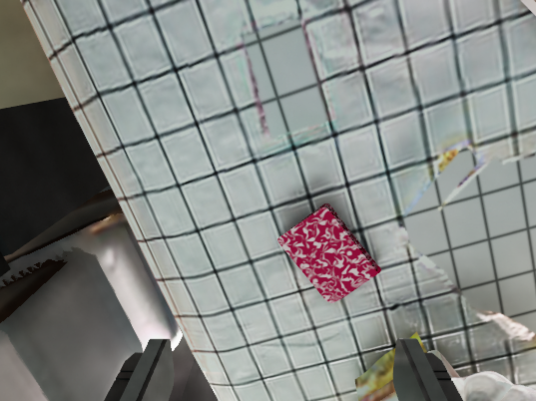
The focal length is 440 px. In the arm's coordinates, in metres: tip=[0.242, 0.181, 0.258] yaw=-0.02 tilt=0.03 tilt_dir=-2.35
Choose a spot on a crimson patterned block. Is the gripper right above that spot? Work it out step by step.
Crimson patterned block: at (315, 254)
Going straight down, the gripper lands at: (289, 178)
Error right in the image ≈ 0.026 m
Error up in the image ≈ -0.071 m
Image right, in the arm's axes = (cos(yaw), sin(yaw)) = (cos(-0.02), sin(-0.02)) = (1.000, -0.020)
Image up, in the arm's axes = (-sin(yaw), cos(yaw)) = (0.020, 1.000)
Move = error right · image right + error up · image up = 0.026 · (1.000, -0.020) + (-0.071) · (0.020, 1.000) = (0.025, -0.072) m
Target = tip + move = (0.242, 0.181) + (0.025, -0.072) = (0.267, 0.109) m
Length of the move = √(0.025² + (-0.072)²) = 0.076 m
Lined up (within 0.02 m)? 0.076 ≥ 0.02, so no
